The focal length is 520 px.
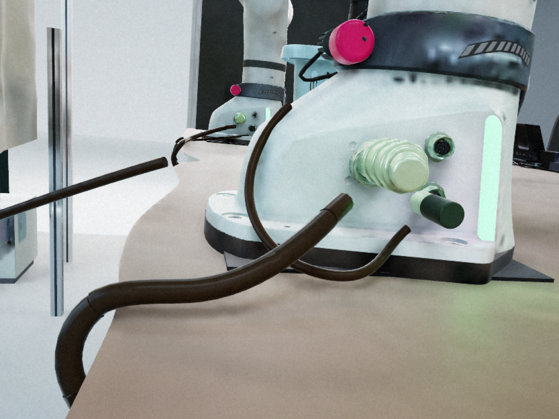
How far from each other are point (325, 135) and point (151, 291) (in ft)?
0.490

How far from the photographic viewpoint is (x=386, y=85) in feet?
1.023

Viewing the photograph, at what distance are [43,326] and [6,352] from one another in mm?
212

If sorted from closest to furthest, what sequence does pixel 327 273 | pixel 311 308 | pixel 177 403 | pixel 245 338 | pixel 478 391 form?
1. pixel 177 403
2. pixel 478 391
3. pixel 245 338
4. pixel 311 308
5. pixel 327 273

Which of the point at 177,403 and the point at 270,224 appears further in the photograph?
the point at 270,224

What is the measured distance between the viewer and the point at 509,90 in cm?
32.2

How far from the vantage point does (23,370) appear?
1551 mm

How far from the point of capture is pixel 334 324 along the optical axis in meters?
0.216

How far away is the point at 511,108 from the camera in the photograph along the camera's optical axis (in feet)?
1.068

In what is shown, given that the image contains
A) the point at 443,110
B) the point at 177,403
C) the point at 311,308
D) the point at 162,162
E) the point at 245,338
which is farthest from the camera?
the point at 162,162

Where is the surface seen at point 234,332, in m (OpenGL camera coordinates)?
(-0.017, -0.048, -0.200)

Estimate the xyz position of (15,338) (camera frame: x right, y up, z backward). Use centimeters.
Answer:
(-87.7, -43.3, -174.7)

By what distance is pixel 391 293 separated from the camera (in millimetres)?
263

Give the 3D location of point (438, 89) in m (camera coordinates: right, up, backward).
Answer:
(0.095, 0.071, -0.308)

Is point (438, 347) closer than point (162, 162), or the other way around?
point (438, 347)

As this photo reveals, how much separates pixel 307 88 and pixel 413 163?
537 mm

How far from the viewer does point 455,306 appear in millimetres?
252

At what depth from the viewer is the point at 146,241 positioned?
322mm

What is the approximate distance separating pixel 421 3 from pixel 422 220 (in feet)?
0.426

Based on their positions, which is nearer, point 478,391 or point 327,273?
point 478,391

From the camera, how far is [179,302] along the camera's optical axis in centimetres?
20.3

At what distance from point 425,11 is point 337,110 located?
0.080m

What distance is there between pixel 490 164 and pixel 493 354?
0.463 feet
